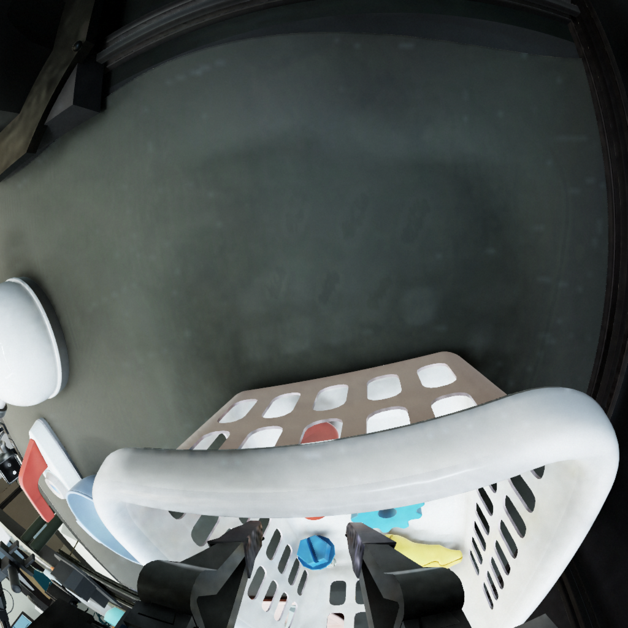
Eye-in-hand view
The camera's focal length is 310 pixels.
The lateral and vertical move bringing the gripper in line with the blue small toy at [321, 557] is 0 in to the right and 3 in down.
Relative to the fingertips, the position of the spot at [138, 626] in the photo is lower.
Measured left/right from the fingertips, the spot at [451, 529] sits 5 in to the right.
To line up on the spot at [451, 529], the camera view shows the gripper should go down.
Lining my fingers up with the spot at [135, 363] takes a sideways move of 5 in to the left.
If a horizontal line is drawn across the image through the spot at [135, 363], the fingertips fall below it.
